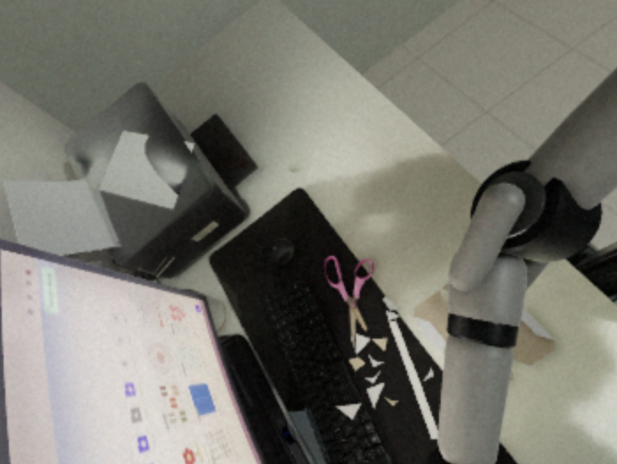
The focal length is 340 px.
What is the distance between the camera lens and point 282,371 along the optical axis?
66.7 centimetres

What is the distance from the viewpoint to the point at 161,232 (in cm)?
65.2

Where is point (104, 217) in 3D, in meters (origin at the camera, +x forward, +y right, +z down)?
(0.700, -0.434, -0.030)

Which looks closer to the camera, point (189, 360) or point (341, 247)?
point (189, 360)

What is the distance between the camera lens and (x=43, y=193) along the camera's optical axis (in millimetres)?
658

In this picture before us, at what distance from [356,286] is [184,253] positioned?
0.387m

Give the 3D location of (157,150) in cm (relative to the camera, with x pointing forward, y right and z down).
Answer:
(71.8, -32.6, -17.4)

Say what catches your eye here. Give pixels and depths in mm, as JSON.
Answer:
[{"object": "long white paper strip", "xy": [395, 327], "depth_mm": 647}, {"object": "black keyboard", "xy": [314, 367], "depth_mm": 643}, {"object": "black printer", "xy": [185, 173], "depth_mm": 680}, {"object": "black desk mat", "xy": [237, 274], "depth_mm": 758}]

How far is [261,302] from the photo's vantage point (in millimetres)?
723

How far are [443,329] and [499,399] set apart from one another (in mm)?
308

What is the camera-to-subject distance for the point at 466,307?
0.345m

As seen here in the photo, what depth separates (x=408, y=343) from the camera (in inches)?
24.96

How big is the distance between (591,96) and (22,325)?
1.719 ft

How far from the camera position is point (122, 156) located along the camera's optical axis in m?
0.739

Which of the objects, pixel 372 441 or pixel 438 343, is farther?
pixel 438 343

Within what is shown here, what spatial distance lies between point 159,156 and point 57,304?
1.473 ft

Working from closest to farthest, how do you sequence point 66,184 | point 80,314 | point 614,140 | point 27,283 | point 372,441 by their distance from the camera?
point 614,140, point 27,283, point 80,314, point 372,441, point 66,184

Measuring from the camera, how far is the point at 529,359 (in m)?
0.584
